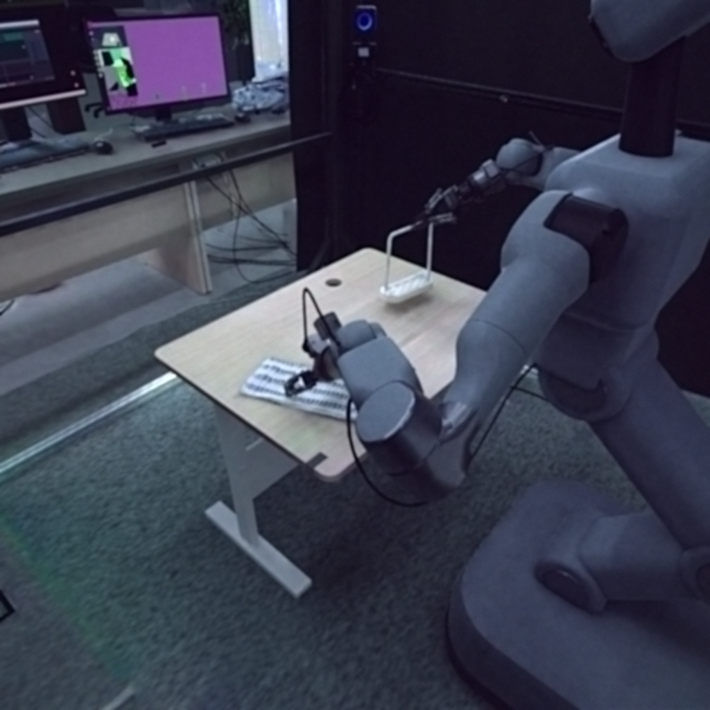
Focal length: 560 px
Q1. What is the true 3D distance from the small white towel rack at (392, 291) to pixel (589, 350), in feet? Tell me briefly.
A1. 2.2 feet or so.

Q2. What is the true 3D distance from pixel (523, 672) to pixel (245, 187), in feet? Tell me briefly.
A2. 7.9 feet or so.

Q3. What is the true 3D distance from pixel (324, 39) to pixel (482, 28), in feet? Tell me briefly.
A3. 2.0 feet or so.

